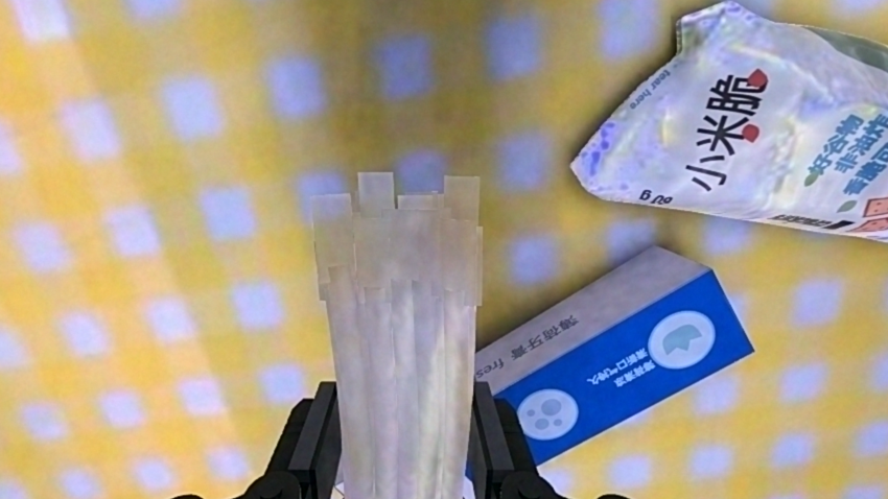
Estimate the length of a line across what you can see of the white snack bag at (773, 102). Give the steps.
Actual size ~ 8.4 cm
Edges: (754, 221), (787, 24)
Size in the image = sqrt((787 - 754)**2 + (221 - 24)**2) = 200 px
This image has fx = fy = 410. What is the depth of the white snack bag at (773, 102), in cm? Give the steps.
Distance = focal length * actual size / size in the image = 410 * 8.4 / 200 = 17.2 cm
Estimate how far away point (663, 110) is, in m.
0.188
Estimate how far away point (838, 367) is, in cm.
24.7
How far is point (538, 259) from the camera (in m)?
0.225
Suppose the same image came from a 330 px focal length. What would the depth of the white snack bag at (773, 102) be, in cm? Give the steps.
Distance = focal length * actual size / size in the image = 330 * 8.4 / 200 = 13.9 cm
